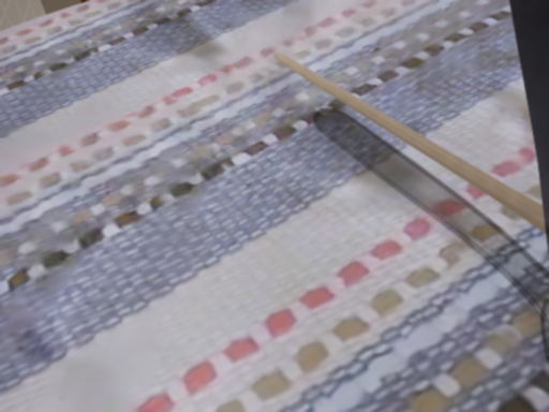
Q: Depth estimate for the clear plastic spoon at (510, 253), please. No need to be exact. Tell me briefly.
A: 7 inches, roughly.
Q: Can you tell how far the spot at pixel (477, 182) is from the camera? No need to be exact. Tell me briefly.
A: 8 inches from the camera.
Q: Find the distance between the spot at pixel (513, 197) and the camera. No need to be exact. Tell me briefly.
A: Depth: 8 inches.
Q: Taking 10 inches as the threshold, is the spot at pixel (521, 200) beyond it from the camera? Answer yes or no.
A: No
